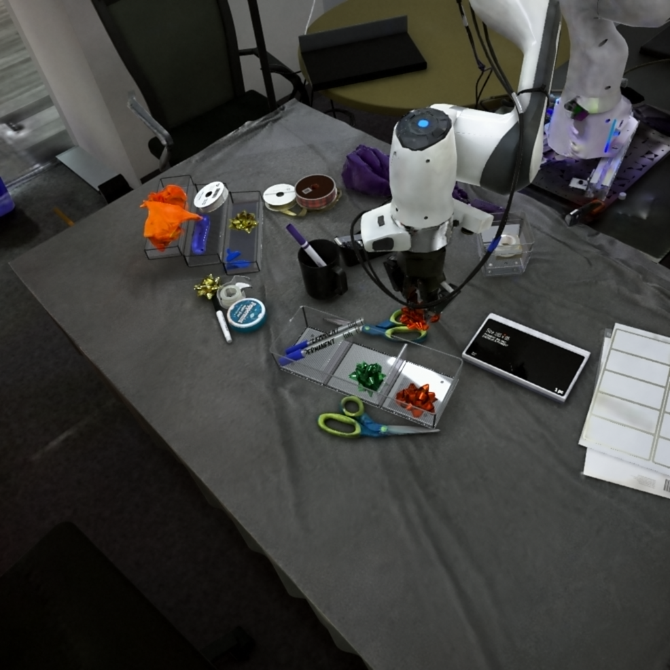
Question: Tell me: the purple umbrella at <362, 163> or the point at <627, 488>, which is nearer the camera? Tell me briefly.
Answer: the point at <627, 488>

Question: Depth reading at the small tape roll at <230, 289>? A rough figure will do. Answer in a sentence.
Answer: I'd say 1.3 m.

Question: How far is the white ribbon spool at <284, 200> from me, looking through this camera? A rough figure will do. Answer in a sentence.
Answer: The depth is 1.4 m.

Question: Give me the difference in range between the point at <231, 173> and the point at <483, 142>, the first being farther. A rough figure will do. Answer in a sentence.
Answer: I'd say 0.8 m.

